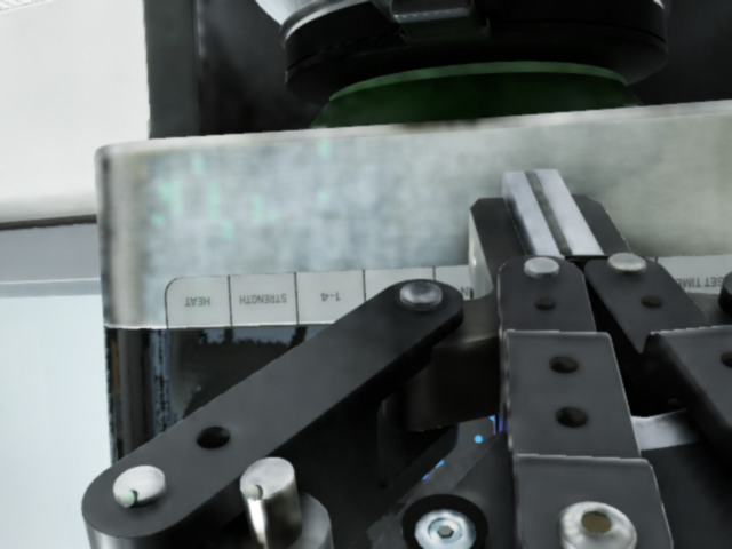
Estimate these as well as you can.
Euclidean the point at 337,332–the point at 78,14 (cm): 76
closer to viewer the point at 78,14 vs the point at 217,536: point at 217,536
distance camera to the point at 723,5 (cm): 28
the point at 642,315 depth (cm): 11
depth at the point at 337,332 (cm): 11
the point at 692,152 distance from lens (cm): 18
